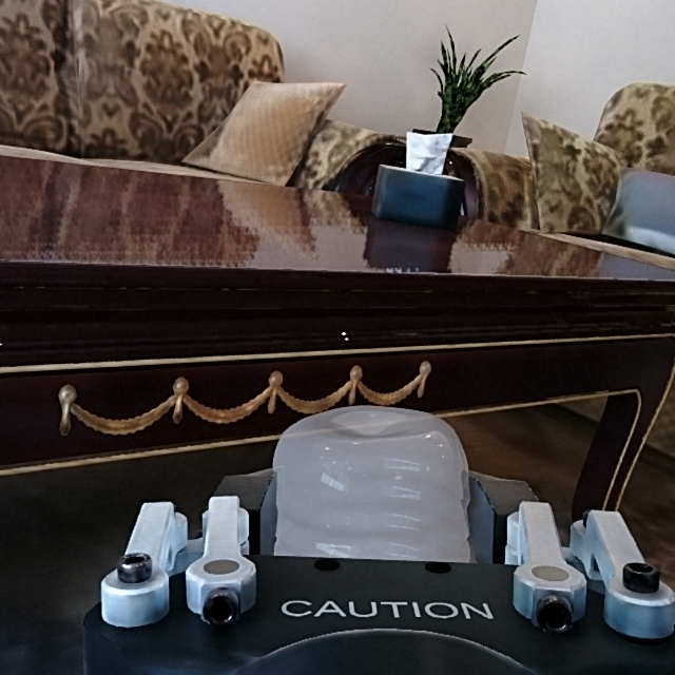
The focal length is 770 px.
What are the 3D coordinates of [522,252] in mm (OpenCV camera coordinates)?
(296, -136, 1231)

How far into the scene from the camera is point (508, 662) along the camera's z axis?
0.091m

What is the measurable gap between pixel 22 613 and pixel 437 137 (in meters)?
1.003

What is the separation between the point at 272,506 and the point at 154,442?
0.590 m

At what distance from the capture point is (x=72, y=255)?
655mm

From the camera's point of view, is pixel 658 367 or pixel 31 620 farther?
pixel 658 367

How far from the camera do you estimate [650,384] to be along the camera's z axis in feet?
4.326

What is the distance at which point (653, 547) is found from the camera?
1443 mm

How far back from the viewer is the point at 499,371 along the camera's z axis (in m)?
1.059

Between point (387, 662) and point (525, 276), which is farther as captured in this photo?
point (525, 276)

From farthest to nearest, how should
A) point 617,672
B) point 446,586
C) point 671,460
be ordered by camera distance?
point 671,460 → point 446,586 → point 617,672

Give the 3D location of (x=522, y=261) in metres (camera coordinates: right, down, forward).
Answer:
(0.271, -0.112, 1.127)

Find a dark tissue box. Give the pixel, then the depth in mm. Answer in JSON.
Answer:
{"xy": [437, 192], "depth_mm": 1349}

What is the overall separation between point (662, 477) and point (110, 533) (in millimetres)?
1270

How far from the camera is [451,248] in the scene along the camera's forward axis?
3.717 ft

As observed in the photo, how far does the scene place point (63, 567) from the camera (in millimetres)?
1083

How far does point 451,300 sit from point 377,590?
81.5cm

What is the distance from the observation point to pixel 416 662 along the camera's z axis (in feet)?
0.274
